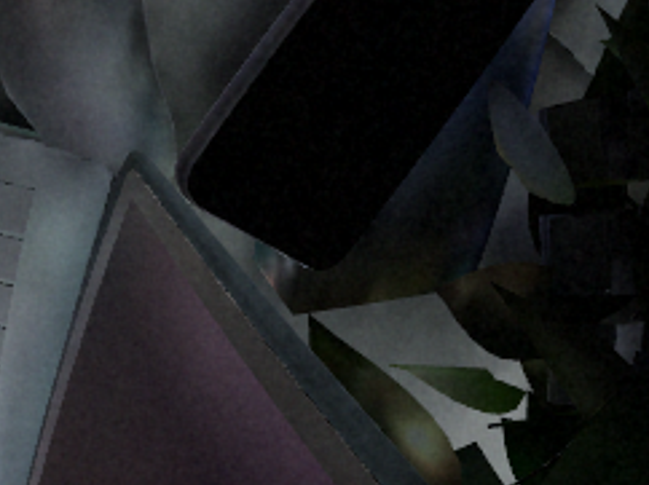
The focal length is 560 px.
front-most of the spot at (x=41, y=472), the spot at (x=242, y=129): The spot at (x=242, y=129)
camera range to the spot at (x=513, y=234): 0.27 metres
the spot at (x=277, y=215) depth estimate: 0.18 metres
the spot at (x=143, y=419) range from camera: 0.14 metres
